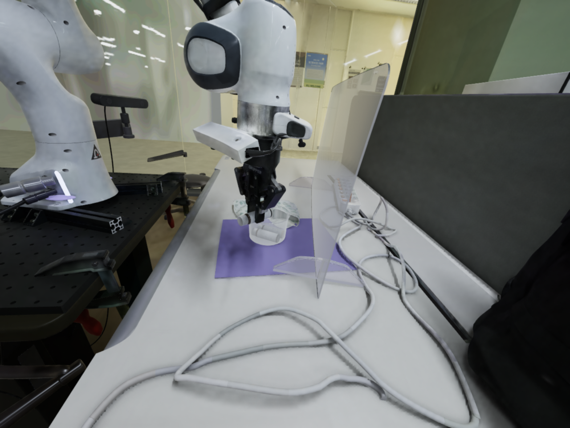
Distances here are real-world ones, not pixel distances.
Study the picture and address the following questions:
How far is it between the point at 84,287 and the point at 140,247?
29.8 cm

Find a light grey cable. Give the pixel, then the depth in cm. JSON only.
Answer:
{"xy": [246, 351], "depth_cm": 34.8}

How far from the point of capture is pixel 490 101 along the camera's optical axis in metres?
0.54

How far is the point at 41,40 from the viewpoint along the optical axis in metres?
0.43

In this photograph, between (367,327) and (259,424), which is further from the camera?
(367,327)

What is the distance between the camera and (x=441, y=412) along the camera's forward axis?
304mm

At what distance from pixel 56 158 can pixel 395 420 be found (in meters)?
0.78

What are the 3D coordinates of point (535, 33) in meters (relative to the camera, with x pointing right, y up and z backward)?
(1.419, 1.022, -1.322)

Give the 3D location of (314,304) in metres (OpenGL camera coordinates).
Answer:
(0.056, -0.174, -0.449)

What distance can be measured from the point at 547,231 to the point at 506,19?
1.63 m

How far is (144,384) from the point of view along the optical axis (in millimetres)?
307

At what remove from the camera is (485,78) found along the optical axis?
1431 millimetres

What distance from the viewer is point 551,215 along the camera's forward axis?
42.7cm

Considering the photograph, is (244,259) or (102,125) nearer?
(244,259)

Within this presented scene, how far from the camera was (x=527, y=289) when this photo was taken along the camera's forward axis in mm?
369

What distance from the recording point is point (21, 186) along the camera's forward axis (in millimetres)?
475

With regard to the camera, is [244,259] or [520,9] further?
[520,9]

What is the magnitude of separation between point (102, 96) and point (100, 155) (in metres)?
0.23

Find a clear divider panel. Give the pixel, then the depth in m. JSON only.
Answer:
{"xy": [327, 192], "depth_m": 0.540}
